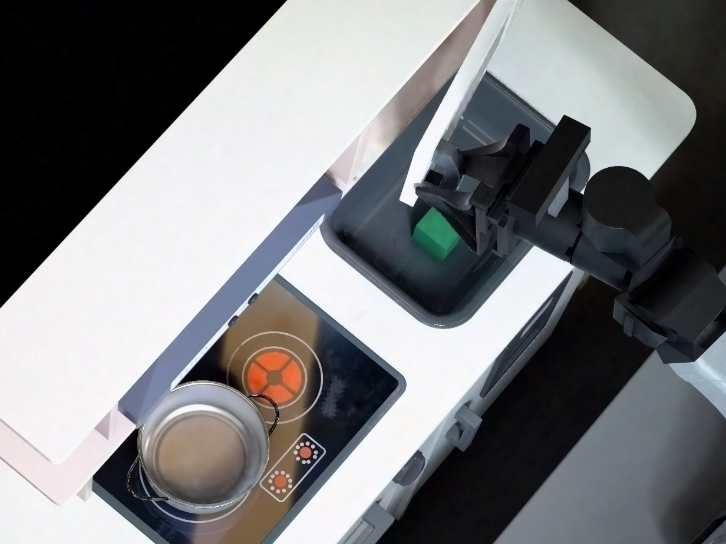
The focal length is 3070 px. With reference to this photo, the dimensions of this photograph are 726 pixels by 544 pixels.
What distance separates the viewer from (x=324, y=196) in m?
2.643

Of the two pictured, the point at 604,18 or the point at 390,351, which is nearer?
the point at 390,351

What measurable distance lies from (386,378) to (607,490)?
0.886 ft

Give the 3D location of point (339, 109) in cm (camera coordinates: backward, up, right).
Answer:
(-255.2, 13.5, -2.0)

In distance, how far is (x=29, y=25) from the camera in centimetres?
356.9

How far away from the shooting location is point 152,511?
283.1 cm

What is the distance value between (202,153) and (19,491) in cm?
46.4

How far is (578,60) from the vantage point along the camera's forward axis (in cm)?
302.6

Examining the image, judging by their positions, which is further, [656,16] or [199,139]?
[656,16]

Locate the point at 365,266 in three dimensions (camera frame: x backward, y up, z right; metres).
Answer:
(-2.928, 0.005, 0.003)

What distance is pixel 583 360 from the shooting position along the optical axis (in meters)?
3.513

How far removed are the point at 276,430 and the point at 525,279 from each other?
28.7 centimetres

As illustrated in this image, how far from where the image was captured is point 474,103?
3.039m

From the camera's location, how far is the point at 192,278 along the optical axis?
8.172 feet

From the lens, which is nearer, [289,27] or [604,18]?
[289,27]

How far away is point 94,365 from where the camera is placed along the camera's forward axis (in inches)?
96.80

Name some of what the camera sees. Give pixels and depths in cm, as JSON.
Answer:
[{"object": "silver metal pot", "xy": [194, 457], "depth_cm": 285.1}]

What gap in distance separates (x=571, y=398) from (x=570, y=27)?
602 millimetres
